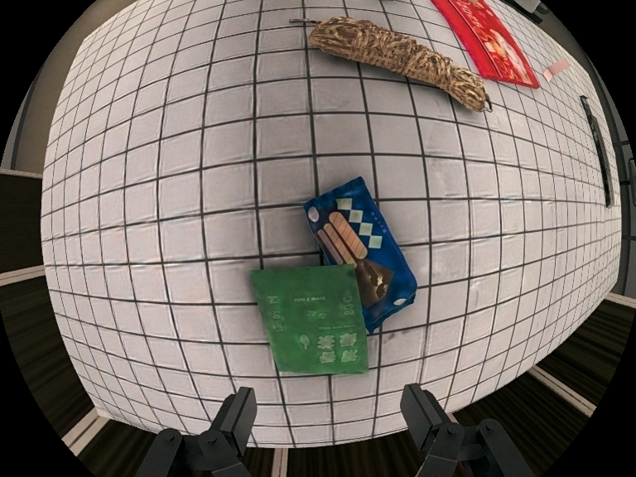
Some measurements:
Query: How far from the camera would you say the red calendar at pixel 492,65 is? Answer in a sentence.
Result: The distance from the camera to the red calendar at pixel 492,65 comes out to 6.2 inches.
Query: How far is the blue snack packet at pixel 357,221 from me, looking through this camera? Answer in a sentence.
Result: From the lens, the blue snack packet at pixel 357,221 is about 5.9 inches away.
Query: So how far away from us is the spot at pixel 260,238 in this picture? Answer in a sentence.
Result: From where the picture was taken, the spot at pixel 260,238 is about 6.6 inches away.
